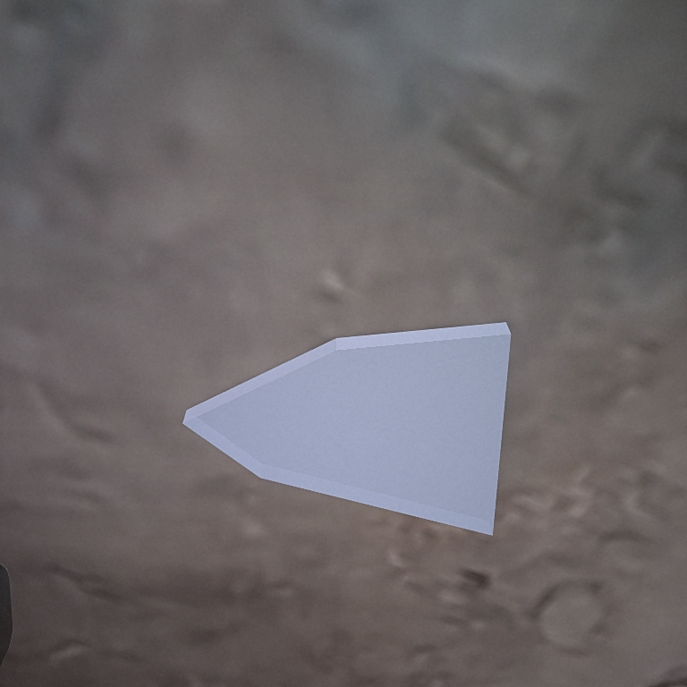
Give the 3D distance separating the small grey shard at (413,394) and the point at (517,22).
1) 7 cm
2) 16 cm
1)
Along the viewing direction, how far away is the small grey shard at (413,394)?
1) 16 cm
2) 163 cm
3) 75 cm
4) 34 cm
1)
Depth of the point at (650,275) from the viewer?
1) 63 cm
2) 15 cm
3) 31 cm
2)
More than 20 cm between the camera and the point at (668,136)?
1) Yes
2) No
2)
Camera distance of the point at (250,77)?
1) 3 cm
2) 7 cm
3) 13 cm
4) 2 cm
3)
